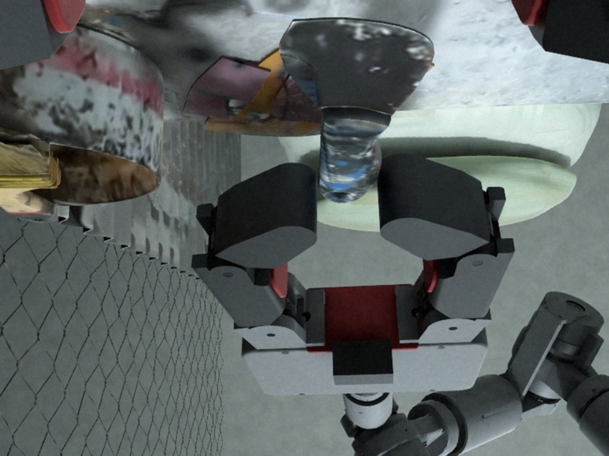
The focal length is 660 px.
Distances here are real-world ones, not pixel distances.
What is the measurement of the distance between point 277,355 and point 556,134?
43.81 inches

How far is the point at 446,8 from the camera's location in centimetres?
38.9

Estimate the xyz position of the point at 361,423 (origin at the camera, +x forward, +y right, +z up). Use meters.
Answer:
(0.645, 0.056, -0.192)

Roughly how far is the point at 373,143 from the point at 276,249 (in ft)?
0.284

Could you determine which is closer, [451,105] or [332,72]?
[332,72]

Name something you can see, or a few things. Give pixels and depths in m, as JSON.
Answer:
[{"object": "wide paint brush", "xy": [24, 171], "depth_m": 0.375}, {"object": "flat mauve shard", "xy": [239, 82], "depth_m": 0.477}, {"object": "putty knife", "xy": [367, 56], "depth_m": 0.219}]

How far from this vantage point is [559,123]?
53.77 inches

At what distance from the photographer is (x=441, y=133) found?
54.44 inches

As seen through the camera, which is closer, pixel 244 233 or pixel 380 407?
pixel 244 233

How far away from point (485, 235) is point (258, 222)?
114mm

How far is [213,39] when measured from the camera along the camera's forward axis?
42.0 centimetres

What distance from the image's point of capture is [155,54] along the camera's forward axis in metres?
0.438

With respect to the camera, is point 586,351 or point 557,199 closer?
point 586,351

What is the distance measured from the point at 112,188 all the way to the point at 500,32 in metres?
0.316

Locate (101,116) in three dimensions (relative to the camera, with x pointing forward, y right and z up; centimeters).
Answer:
(39.6, -12.2, 6.7)

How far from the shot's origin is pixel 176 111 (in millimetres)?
547

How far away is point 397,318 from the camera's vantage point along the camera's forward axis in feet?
1.510

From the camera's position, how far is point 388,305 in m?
0.470
